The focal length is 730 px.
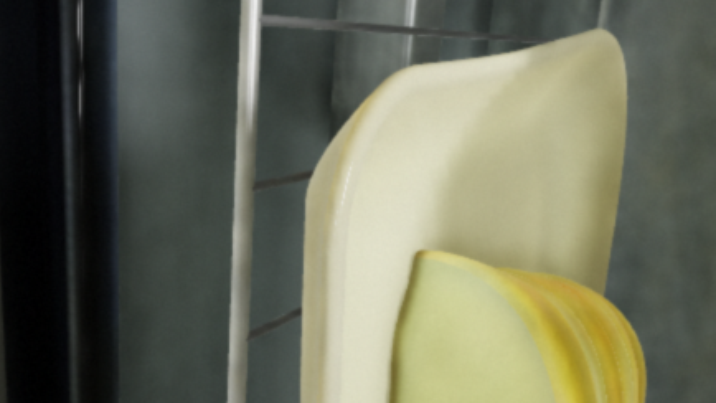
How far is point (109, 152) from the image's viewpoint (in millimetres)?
138

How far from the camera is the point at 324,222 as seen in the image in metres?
0.063

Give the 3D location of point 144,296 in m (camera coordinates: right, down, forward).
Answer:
(-0.048, 0.021, 0.160)

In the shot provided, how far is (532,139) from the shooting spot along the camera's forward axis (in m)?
0.155

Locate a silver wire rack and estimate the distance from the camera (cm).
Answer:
(238, 392), 12.0 cm

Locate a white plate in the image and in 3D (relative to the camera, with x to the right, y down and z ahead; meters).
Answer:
(469,174), at (0.019, -0.005, 0.125)

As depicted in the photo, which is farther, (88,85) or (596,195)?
(596,195)

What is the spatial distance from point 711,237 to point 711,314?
30mm

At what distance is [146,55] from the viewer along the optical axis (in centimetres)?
14.9

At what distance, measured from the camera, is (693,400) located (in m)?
0.293

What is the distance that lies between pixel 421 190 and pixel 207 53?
0.079 metres

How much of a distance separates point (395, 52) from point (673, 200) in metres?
0.146

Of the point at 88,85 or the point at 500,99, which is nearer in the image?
the point at 500,99

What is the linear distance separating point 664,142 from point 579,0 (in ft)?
0.211

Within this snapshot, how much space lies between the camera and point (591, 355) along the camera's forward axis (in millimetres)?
119

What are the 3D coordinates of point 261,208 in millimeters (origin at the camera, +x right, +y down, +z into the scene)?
(-26, 2, 192)

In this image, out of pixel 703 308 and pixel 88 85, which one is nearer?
pixel 88 85

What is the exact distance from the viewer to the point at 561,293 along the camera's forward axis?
0.132 metres

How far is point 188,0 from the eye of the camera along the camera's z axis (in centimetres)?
15.7
